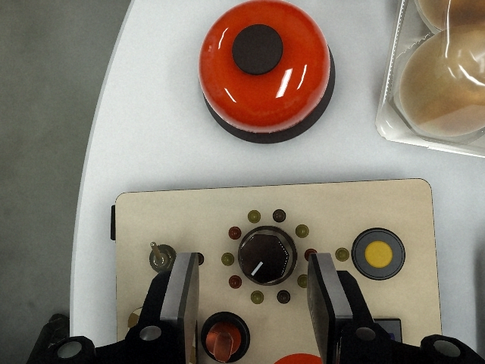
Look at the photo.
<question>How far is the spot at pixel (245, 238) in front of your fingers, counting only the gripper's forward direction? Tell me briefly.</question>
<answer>42 millimetres forward.</answer>
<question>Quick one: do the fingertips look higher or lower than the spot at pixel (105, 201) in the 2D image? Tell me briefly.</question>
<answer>The fingertips are lower in the 2D image.</answer>
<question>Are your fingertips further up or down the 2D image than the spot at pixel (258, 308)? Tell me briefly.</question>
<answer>The fingertips are further up in the 2D image.</answer>
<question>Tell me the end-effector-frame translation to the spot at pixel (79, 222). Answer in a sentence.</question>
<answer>The hand-frame displacement from the fingertips to the spot at pixel (79, 222) is 97 millimetres left, 26 millimetres down and 90 millimetres forward.</answer>
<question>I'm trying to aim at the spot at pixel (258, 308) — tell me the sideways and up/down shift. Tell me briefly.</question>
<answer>3 millimetres right and 41 millimetres down, then it's aligned.</answer>
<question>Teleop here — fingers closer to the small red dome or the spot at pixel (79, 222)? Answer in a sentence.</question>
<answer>Closer one's the small red dome.</answer>
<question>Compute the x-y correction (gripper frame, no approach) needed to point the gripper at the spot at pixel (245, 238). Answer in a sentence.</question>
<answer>The sideways and vertical offset from the gripper's axis to the spot at pixel (245, 238) is 3 millimetres left and 10 millimetres down.</answer>
